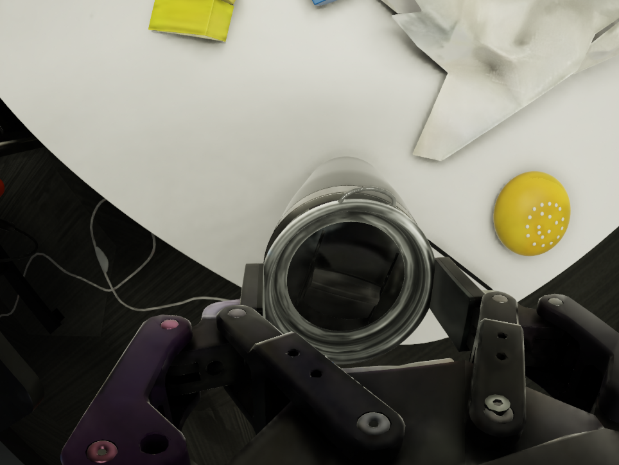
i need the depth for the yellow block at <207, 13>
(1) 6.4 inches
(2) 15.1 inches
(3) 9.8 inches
(3) 9.8 inches
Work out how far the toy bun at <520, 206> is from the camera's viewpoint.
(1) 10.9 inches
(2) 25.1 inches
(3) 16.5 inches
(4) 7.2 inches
(1) 10.9 inches
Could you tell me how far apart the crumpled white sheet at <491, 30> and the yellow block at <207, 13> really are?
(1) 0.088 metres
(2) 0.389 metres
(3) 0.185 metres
(3) 0.185 metres
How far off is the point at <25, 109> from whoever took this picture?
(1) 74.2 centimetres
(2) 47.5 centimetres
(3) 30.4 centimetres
(3) 30.4 centimetres
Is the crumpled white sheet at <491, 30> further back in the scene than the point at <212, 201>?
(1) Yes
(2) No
(2) No
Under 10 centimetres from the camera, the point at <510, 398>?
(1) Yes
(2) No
(1) Yes
